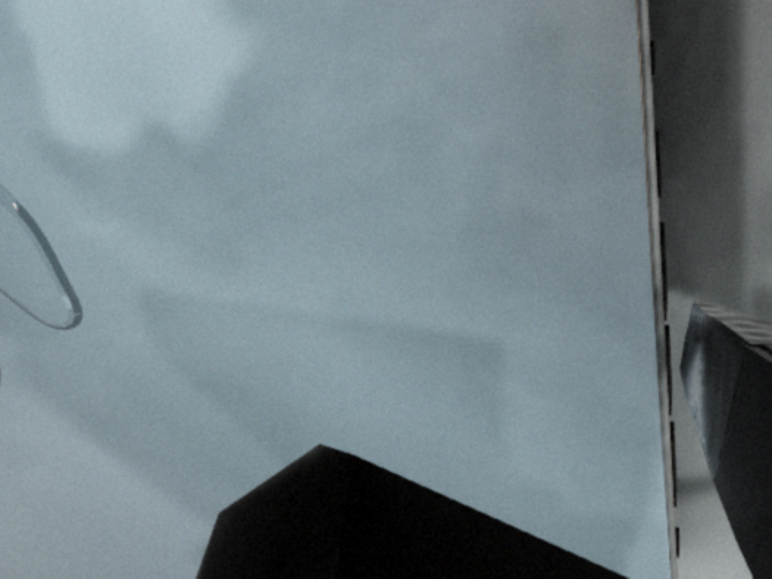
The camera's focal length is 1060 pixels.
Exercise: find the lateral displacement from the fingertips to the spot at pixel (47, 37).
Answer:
Left 3.8cm
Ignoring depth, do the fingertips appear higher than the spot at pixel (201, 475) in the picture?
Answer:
Yes
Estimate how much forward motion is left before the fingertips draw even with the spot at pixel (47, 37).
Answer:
1.4cm
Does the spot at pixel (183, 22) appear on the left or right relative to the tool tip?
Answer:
Left
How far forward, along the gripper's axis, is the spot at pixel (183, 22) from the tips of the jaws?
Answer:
0.8cm
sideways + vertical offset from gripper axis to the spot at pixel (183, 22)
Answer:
Left 2.0cm / up 4.0cm
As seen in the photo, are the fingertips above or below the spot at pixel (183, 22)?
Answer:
Below
